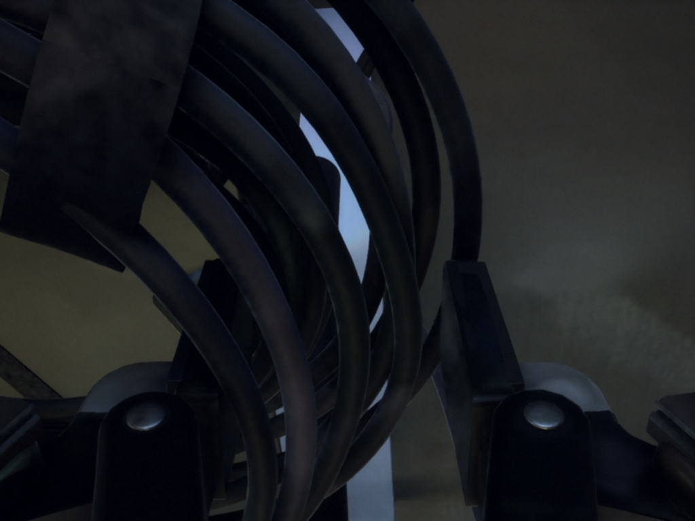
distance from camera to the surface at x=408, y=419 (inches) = 64
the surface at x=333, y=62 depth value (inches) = 4
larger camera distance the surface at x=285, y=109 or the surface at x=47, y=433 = surface at x=47, y=433
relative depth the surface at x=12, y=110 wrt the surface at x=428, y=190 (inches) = -1
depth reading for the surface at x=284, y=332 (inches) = 4
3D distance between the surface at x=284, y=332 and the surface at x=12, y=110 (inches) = 2
